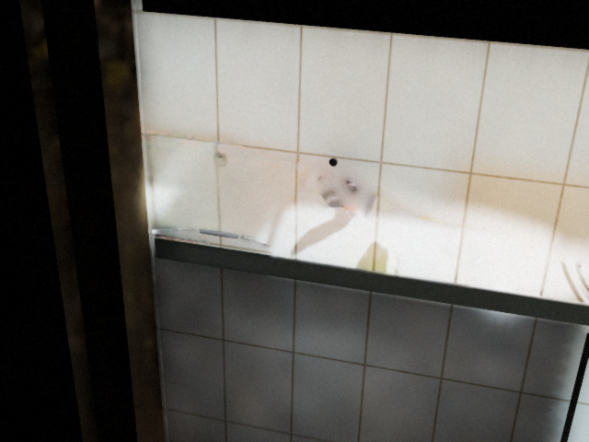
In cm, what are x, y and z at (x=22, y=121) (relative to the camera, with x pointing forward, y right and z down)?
(171.5, -60.4, -22.2)

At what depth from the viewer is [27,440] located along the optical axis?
2.212m

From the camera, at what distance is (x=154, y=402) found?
2303 millimetres

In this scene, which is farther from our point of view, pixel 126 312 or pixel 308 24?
pixel 126 312

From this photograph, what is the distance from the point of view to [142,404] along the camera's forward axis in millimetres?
2211

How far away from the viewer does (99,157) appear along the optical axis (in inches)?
71.00

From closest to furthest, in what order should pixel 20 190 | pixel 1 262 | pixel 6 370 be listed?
pixel 20 190 → pixel 1 262 → pixel 6 370

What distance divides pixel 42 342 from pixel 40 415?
0.267m

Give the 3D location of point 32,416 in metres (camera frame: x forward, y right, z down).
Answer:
(2.159, -0.732, 0.547)

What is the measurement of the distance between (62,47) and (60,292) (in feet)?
1.988

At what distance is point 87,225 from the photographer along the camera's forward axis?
1904mm

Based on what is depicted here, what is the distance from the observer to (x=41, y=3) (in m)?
1.660

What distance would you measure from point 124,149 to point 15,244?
1.167 feet

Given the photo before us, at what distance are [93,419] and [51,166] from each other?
0.805 m

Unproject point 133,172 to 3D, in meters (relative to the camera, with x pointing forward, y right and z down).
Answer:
(1.940, -0.404, -0.121)

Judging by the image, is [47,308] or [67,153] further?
[47,308]

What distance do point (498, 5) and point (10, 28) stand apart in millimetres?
1016

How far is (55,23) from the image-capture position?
5.492ft

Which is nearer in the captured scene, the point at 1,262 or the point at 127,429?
the point at 1,262

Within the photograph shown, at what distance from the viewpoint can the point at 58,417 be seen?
7.000 feet

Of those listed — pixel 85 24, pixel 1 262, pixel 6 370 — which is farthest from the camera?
pixel 6 370

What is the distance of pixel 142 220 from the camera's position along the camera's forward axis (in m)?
2.032

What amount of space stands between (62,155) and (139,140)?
20.4 centimetres
